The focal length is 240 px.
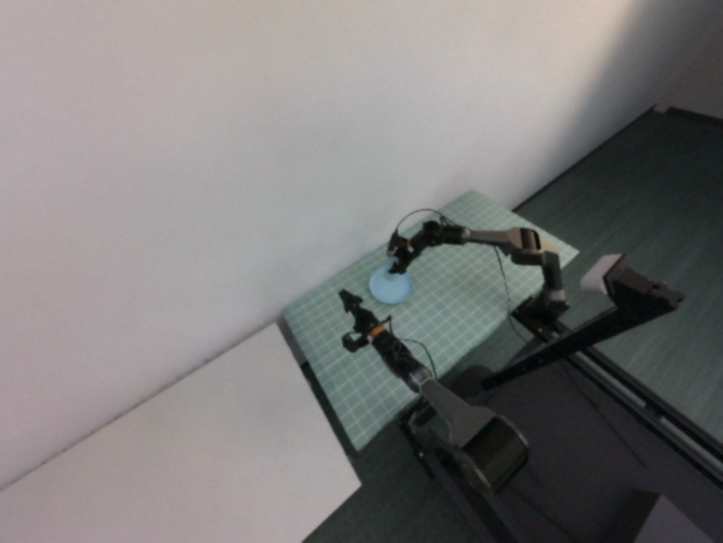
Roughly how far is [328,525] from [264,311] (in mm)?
1109

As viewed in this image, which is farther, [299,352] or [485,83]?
[299,352]

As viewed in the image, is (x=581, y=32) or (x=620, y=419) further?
(x=581, y=32)

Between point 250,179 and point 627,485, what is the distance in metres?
1.283

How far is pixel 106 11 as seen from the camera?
32.0cm

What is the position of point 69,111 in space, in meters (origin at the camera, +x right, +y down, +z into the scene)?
(-0.436, -0.239, 0.353)

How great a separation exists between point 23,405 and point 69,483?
0.307 m

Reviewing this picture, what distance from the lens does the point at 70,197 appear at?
411 millimetres

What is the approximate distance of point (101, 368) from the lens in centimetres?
65.8

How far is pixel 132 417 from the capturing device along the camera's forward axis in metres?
0.785

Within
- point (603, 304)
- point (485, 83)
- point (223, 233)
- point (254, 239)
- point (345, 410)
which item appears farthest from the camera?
point (603, 304)

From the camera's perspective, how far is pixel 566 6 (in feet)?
2.857

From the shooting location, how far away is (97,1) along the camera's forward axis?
0.312 meters

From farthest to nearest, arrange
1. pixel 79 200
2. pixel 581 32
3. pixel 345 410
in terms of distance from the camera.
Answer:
pixel 581 32 → pixel 345 410 → pixel 79 200

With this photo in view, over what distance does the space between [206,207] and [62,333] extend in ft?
1.416

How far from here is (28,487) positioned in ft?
2.288

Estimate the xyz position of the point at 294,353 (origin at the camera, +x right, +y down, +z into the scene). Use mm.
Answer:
(-380, 463, 1337)

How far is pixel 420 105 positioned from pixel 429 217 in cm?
57.4

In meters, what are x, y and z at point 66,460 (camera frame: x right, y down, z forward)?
(-0.910, 0.583, 0.728)

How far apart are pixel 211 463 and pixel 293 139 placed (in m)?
0.943

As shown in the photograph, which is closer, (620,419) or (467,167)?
(620,419)

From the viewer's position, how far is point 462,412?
1.285 ft

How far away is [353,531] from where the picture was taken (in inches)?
44.41
